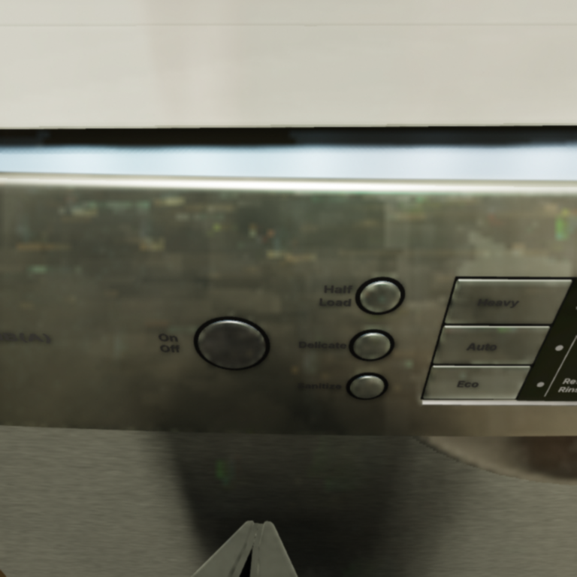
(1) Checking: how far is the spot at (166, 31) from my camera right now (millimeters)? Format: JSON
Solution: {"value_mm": 99}
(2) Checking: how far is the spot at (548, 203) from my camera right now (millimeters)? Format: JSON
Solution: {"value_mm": 113}
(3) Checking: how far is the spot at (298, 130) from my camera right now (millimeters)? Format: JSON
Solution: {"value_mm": 134}
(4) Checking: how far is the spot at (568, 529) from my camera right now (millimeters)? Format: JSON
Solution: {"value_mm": 227}
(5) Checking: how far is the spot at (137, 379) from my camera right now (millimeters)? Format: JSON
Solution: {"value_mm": 154}
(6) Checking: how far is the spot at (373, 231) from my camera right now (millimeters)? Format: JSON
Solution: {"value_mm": 118}
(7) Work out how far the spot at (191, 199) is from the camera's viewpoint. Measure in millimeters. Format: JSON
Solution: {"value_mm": 113}
